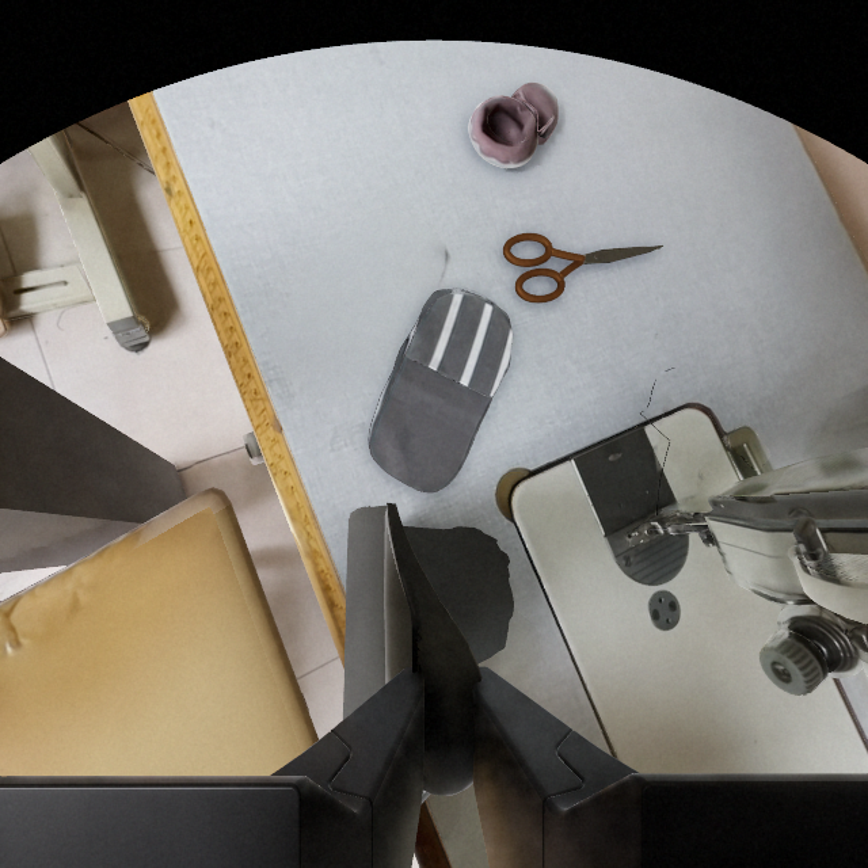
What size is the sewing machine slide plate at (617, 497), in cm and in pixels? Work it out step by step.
True size ≈ 5.9 cm
Opposite edges: (606, 440), (640, 517)
Size in pixels = √((640 - 606)² + (517 - 440)²) = 84 px
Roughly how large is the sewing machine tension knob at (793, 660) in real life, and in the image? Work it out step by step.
True size ≈ 2.3 cm
Opposite edges: (773, 682), (812, 642)
Size in pixels = √((812 - 773)² + (682 - 642)²) = 56 px
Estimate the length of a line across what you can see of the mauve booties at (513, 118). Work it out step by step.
True size ≈ 5.0 cm
Opposite edges: (504, 95), (530, 159)
Size in pixels = √((530 - 504)² + (159 - 95)²) = 69 px
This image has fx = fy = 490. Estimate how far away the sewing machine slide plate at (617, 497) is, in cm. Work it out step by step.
Depth = focal length × true size / size in pixels = 490 × 5.9 / 84 = 34.4 cm
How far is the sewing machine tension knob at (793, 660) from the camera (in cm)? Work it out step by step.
Depth = focal length × true size / size in pixels = 490 × 2.3 / 56 = 20.1 cm
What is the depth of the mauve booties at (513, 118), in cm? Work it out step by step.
Depth = focal length × true size / size in pixels = 490 × 5.0 / 69 = 35.5 cm
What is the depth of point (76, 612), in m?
0.48
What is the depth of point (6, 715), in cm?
43.9
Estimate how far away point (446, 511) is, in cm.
31.1
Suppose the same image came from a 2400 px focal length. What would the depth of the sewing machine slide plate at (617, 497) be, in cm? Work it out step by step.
Depth = focal length × true size / size in pixels = 2400 × 5.9 / 84 = 168.6 cm
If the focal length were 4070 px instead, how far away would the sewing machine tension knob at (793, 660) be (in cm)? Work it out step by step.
Depth = focal length × true size / size in pixels = 4070 × 2.3 / 56 = 167.2 cm
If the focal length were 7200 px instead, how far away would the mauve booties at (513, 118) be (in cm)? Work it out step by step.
Depth = focal length × true size / size in pixels = 7200 × 5.0 / 69 = 521.7 cm
